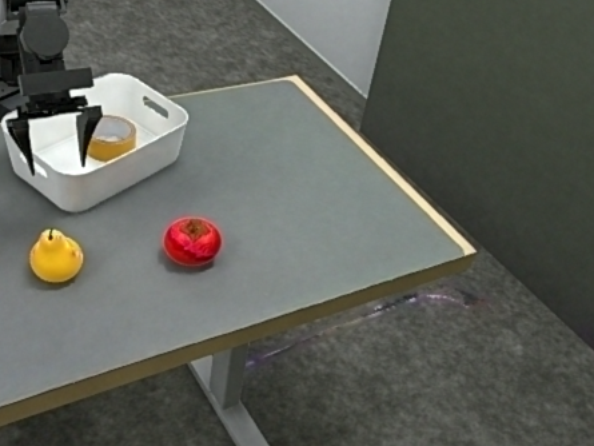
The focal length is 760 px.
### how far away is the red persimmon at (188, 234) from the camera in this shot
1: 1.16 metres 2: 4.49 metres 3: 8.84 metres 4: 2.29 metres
1: 1.16 metres

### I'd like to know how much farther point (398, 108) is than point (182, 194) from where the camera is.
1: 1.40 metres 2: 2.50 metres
1: 1.40 metres

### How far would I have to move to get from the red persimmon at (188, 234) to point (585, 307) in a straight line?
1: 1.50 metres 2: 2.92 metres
1: 1.50 metres

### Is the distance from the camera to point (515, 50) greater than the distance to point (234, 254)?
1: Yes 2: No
1: Yes

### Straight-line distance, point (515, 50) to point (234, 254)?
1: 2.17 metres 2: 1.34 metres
2: 1.34 metres

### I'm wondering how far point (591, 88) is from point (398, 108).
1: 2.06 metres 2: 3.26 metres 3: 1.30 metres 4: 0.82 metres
4: 0.82 metres

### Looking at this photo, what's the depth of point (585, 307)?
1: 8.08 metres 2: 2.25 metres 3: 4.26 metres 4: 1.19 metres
2: 2.25 metres

